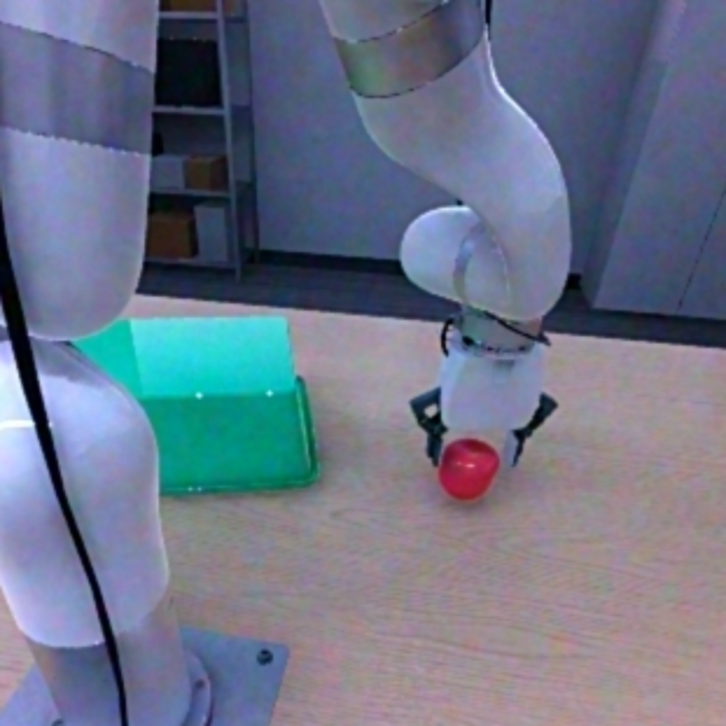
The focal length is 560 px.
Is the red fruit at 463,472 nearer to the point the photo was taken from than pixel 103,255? Nope.
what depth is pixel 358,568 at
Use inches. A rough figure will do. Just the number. 23
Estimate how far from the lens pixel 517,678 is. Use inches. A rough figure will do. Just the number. 19
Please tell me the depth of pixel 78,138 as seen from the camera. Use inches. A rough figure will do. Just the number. 9
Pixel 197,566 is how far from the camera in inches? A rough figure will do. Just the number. 22
